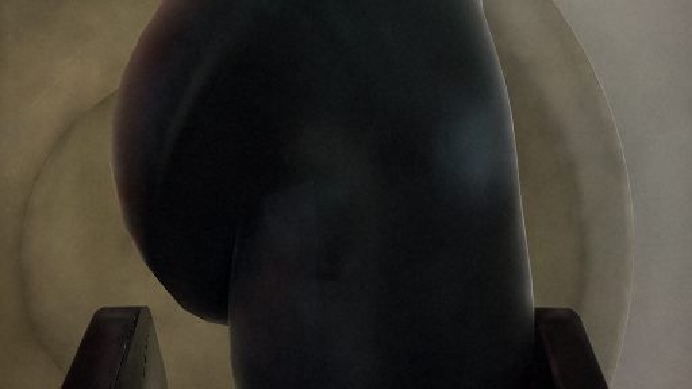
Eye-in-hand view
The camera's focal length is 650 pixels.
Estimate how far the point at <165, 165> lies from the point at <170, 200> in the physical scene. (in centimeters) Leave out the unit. 0.5
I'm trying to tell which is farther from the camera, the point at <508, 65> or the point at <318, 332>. point at <508, 65>
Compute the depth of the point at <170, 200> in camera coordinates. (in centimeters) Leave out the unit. 6.9
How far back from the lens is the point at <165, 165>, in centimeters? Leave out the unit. 6.6
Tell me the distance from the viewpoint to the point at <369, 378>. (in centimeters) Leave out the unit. 7.0
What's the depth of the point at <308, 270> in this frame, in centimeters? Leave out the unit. 7.0
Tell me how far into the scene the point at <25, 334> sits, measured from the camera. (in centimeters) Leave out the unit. 14.2
